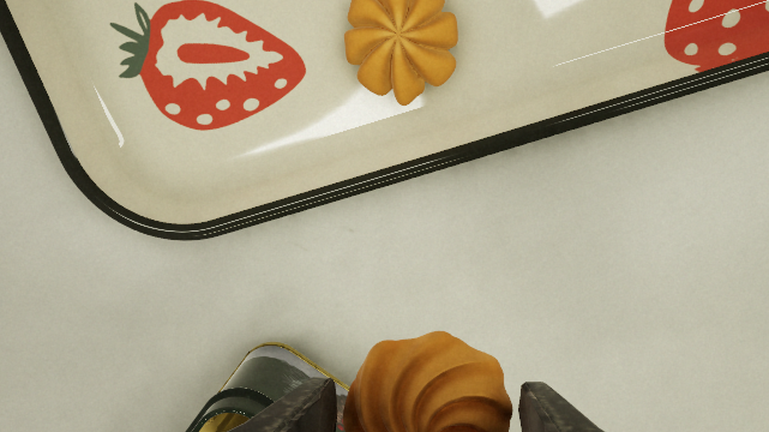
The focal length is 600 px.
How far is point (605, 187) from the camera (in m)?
0.244
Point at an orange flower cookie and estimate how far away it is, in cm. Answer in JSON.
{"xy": [403, 17], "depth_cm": 20.8}
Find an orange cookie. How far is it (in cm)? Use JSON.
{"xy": [421, 419], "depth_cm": 13.6}
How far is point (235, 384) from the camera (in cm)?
22.3
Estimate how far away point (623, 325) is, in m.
0.260
